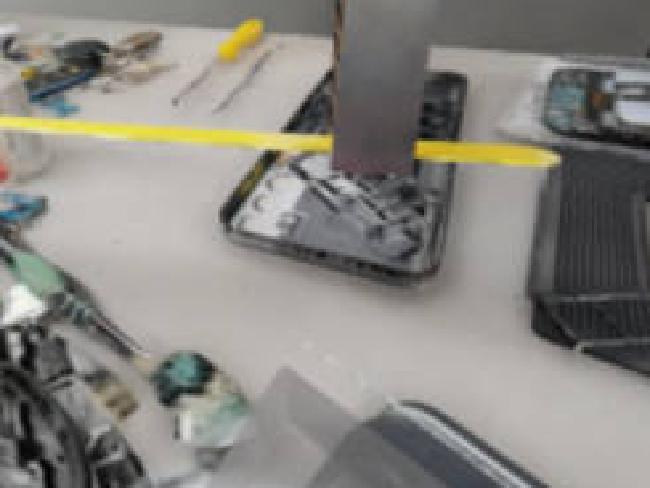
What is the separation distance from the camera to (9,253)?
0.463 ft

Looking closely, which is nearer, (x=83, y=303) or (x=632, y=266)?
(x=83, y=303)

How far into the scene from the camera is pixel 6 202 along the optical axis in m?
0.174

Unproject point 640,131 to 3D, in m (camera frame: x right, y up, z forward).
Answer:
(0.121, 0.051, 0.213)

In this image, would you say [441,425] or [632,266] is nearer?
[441,425]

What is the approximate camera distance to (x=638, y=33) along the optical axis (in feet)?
4.824

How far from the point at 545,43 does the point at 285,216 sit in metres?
1.689

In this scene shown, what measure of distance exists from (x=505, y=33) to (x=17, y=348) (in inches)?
70.03

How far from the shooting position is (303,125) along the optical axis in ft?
0.749

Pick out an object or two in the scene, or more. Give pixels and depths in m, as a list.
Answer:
- black square screw mat (587,208): 0.188 m
- yellow flat stick (38,125): 0.095 m

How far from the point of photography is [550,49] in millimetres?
1571

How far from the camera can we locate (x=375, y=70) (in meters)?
0.086

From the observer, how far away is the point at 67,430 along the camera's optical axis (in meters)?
0.079

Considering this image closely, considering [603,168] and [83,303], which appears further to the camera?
[603,168]

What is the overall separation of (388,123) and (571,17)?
5.646 ft

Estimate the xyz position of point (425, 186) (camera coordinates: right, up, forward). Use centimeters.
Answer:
(3.5, 2.6, 19.1)

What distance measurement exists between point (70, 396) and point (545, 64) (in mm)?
296

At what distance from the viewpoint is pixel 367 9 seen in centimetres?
8.0
